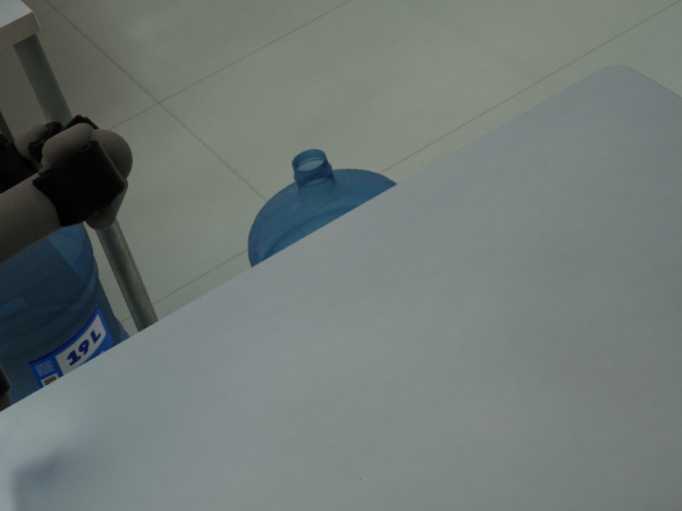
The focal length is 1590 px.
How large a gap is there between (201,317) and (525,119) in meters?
0.395

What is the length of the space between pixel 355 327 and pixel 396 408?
0.117 m

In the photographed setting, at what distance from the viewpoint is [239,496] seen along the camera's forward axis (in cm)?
132.4

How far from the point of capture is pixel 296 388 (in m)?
1.407

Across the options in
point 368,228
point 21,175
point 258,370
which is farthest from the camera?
point 21,175

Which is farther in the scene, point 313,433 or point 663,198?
point 663,198

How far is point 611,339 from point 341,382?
0.238 meters

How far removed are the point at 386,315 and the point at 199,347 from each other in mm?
179

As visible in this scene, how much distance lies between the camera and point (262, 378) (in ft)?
4.682

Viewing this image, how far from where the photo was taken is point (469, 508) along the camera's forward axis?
4.124 ft

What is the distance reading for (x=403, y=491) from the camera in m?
1.287

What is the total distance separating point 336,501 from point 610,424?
0.232 metres

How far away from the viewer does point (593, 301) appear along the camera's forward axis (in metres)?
1.402

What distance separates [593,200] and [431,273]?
0.564ft

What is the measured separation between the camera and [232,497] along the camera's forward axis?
4.348 ft

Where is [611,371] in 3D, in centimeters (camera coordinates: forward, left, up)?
(133.3, -22.7, -9.8)

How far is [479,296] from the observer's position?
1.442 m

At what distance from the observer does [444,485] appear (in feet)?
4.203

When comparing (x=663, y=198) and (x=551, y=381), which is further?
(x=663, y=198)

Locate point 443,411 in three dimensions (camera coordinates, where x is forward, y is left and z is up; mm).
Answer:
(1343, -87, -132)

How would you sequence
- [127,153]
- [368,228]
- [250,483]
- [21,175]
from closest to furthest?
[250,483], [368,228], [127,153], [21,175]

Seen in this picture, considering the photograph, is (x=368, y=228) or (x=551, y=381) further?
(x=368, y=228)

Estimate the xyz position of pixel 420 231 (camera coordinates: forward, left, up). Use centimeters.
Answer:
(153.1, -7.7, 2.3)
